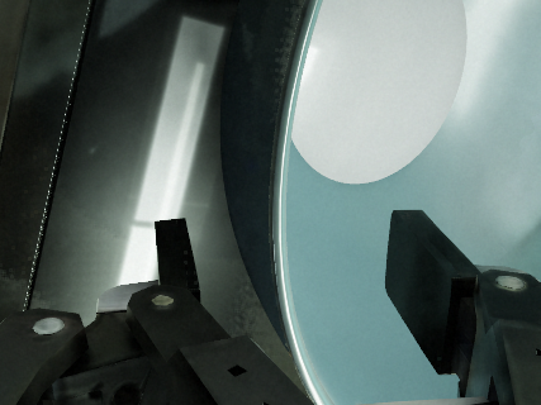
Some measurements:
Gripper pointing at the spot at [212, 156] with under 10 millimetres of offset from its axis? (yes/no)
Answer:
No.
Along the gripper's own up/down axis, how far is the spot at [188, 56] from the gripper's pointing line in mm? Answer in a sentence.
Answer:
Aligning the fingers with the spot at [188, 56], as seen in the wrist camera, takes a vertical move of 20 millimetres up.
What is the forward (approach-axis) distance from the jaw tips to the spot at [212, 156] in mm? Answer in a sentence.
Answer:
Moving straight along its axis, the tool tip reaches the level of the spot at [212, 156] after 162 millimetres.
How far would my fingertips travel in a straight line to get to the spot at [112, 120] in mm? Answer in a sentence.
Answer:
Measured at the fingertips, my distance to the spot at [112, 120] is 149 millimetres.
Which way is the spot at [188, 56], left or right of the gripper jaws? Answer in a sentence.
Answer:
From the hand's current position, the spot at [188, 56] is to the left.
If the gripper moves 90 millimetres in the direction it points, is it still short of the spot at [188, 56], or not? (yes/no)
Answer:
Yes.
